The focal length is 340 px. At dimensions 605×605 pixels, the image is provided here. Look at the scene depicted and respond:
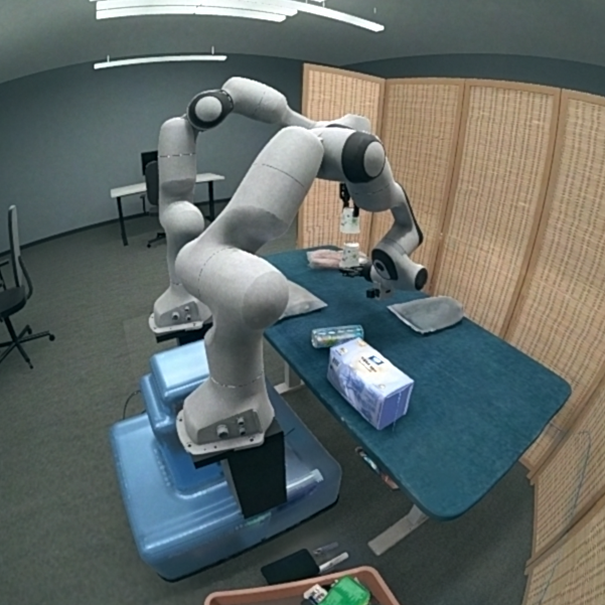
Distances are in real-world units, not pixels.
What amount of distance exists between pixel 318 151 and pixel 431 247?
1275 mm

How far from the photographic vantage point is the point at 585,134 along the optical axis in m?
0.82

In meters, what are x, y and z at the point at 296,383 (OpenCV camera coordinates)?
(-0.035, 0.451, 1.849)

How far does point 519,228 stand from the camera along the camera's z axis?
1189 mm

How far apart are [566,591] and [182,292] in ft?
5.05

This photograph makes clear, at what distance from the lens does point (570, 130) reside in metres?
0.87

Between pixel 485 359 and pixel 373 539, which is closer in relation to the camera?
pixel 485 359

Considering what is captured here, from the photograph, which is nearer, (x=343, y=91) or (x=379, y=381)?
(x=379, y=381)

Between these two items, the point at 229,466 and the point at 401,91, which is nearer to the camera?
the point at 229,466

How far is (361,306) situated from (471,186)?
0.80 metres

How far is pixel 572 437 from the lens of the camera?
1010 mm

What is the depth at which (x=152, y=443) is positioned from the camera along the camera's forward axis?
1045 millimetres

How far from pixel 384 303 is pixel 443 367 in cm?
39.7

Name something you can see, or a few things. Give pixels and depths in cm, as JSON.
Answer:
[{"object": "black flat slab", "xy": [283, 573], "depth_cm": 91.0}]

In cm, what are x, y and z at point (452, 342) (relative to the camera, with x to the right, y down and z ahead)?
(49.1, 12.6, 102.0)

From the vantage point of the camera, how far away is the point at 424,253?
1.69m

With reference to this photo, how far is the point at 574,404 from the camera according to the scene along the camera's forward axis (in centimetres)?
104.3

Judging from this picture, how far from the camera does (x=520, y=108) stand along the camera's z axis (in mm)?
1023
